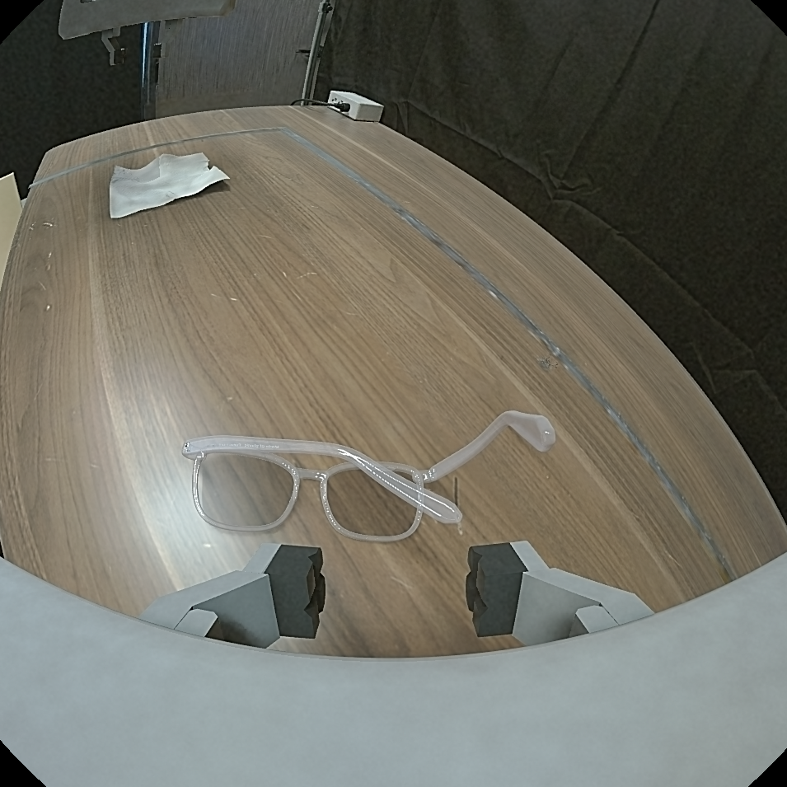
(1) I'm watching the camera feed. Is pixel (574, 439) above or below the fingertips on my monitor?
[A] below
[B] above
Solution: [B] above
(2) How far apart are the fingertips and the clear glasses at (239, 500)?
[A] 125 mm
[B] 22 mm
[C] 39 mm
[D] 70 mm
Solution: [A] 125 mm
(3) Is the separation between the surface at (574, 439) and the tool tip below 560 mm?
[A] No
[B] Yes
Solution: [B] Yes
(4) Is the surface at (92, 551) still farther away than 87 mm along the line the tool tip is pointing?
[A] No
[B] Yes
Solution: [A] No
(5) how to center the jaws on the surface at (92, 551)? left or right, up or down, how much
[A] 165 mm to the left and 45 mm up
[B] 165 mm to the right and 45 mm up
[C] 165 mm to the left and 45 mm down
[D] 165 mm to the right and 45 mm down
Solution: [C] 165 mm to the left and 45 mm down
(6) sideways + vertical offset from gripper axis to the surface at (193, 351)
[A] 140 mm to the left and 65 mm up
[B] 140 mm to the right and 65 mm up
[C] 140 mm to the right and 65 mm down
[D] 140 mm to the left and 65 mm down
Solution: [A] 140 mm to the left and 65 mm up
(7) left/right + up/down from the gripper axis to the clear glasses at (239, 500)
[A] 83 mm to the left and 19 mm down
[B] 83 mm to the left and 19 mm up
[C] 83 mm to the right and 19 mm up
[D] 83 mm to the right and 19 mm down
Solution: [A] 83 mm to the left and 19 mm down
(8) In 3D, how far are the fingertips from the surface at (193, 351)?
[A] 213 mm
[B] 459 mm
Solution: [A] 213 mm
